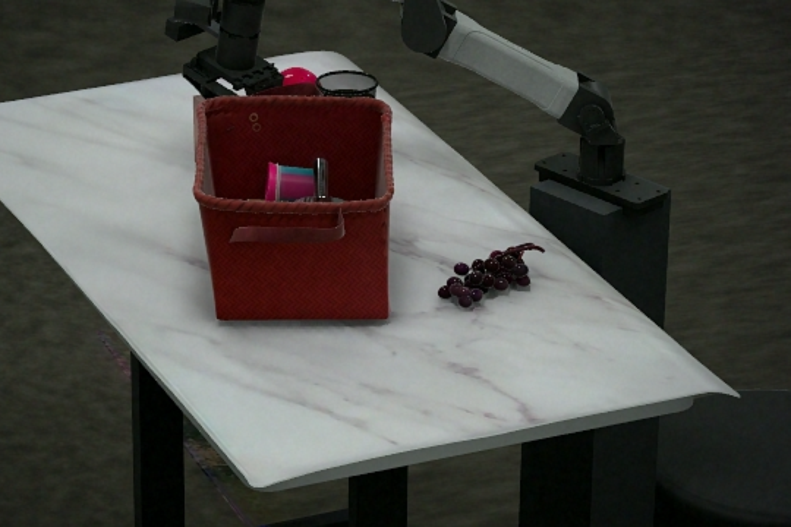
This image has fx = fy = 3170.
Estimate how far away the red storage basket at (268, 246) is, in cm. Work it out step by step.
Physical span ~ 24.1 cm
Opposite edges: (196, 201), (389, 201)
Span in the image = 389 - 196 = 193 px
Depth = focal length * physical span / span in the image = 3170 * 24.1 / 193 = 395.8 cm
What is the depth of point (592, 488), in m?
4.533
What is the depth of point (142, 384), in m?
4.747
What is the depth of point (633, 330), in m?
4.017
